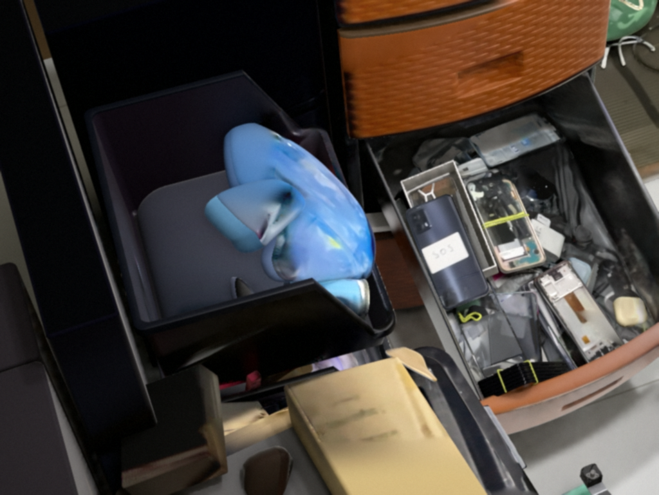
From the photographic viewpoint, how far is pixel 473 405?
182.9 centimetres

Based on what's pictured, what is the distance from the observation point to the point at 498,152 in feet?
7.77

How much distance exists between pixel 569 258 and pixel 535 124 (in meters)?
0.24

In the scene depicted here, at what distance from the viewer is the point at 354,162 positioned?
2245mm

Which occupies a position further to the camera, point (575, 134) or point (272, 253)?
point (575, 134)

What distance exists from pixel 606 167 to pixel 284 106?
1.746 ft

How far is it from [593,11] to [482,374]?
1.845 feet

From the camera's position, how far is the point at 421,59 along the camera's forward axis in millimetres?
2045

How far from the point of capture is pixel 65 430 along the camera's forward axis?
1.65m

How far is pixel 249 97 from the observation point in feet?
6.61

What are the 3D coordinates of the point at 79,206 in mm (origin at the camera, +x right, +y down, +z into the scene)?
(-293, -48, 1694)

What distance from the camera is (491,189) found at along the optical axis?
2.31 metres

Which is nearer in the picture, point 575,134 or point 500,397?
point 500,397

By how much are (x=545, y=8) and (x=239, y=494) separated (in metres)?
0.81

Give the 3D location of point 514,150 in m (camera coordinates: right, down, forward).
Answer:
(0.304, -0.159, 2.378)

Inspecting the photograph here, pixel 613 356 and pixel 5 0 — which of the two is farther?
pixel 613 356

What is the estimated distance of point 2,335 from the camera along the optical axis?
166.7 cm
